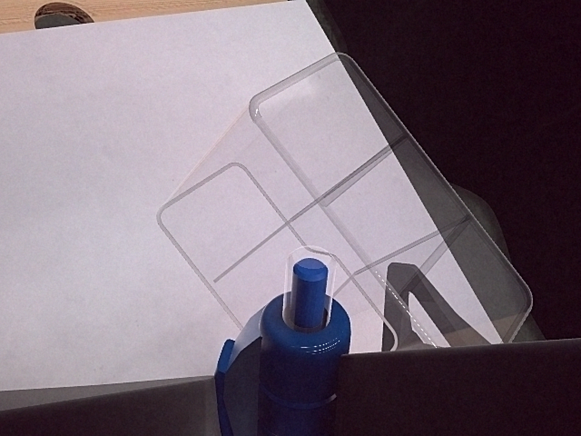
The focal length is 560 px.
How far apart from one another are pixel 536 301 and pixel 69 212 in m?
1.40

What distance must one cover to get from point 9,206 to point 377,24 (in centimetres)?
126.4

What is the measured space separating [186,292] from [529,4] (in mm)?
959

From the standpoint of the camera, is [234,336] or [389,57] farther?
[389,57]

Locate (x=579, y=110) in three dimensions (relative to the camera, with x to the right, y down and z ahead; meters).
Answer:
(0.651, -0.242, 1.272)

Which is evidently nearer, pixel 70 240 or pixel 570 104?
pixel 70 240

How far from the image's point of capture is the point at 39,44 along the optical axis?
1.392 ft

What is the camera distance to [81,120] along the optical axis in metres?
0.42

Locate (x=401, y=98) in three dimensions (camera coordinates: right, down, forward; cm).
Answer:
(26.5, -28.5, 134.6)

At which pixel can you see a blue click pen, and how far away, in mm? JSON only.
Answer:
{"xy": [307, 330], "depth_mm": 67}

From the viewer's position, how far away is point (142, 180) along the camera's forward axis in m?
0.42

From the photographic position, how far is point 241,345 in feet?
0.23

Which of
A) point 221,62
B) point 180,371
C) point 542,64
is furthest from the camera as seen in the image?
point 542,64

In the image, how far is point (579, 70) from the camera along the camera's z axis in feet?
3.84

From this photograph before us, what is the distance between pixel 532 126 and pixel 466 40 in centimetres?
28.4

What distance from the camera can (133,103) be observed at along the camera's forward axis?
0.45 metres

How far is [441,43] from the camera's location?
1238 mm

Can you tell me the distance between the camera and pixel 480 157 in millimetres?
1445
